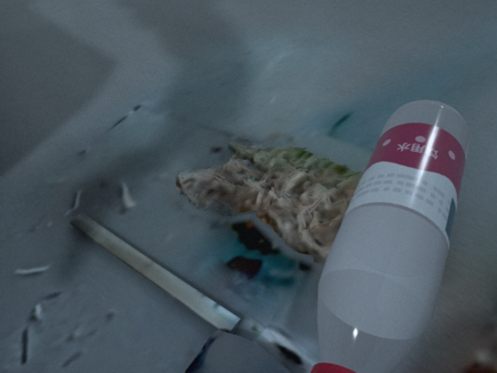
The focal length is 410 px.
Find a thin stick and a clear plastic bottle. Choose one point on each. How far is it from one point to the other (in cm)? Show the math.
Thin stick: at (211, 313), depth ≈ 26.4 cm
Clear plastic bottle: at (372, 265), depth ≈ 21.1 cm
Gap in the image plane ≈ 9.6 cm
Depth gap = 26.4 - 21.1 = 5.3 cm
Straight-line distance = √(gap in the image plane² + depth gap²) = √(9.6² + 5.3²) = 11.0 cm
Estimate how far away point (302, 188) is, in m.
0.339
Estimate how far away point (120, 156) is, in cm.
40.9
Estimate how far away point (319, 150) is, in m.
0.384
